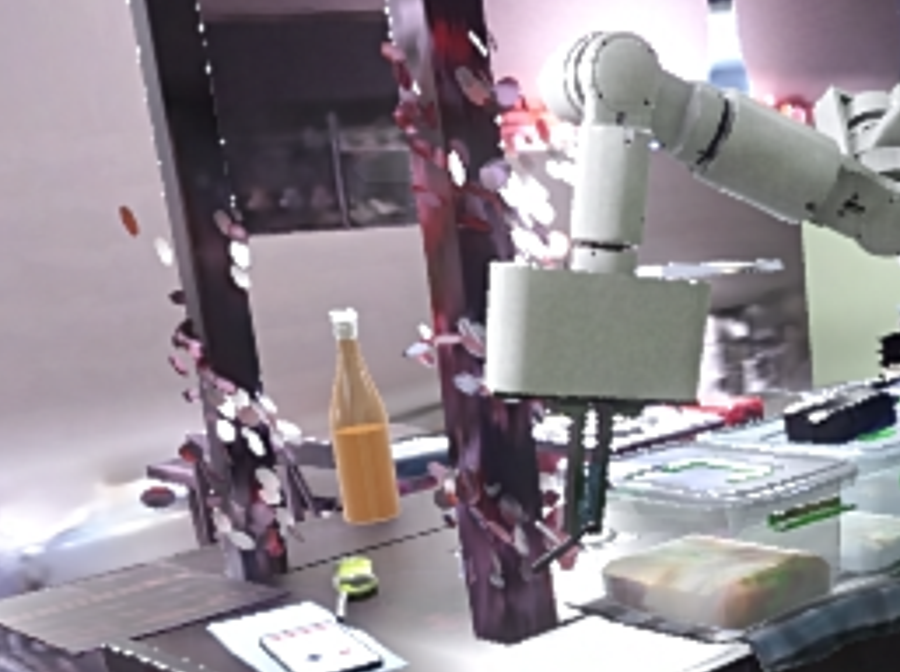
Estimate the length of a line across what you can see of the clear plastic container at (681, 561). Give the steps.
Physical size ~ 22.7 cm
Edge pixels: (599, 570), (840, 552)
Apparent size = sqrt((840 - 599)**2 + (570 - 552)**2) = 242 px
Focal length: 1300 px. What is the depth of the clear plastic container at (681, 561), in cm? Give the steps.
Depth = focal length * physical size / apparent size = 1300 * 22.7 / 242 = 121.9 cm
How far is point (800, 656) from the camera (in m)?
1.100
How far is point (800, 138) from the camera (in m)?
0.970
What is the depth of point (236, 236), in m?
1.434
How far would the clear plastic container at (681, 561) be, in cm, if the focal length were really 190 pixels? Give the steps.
Depth = focal length * physical size / apparent size = 190 * 22.7 / 242 = 17.8 cm
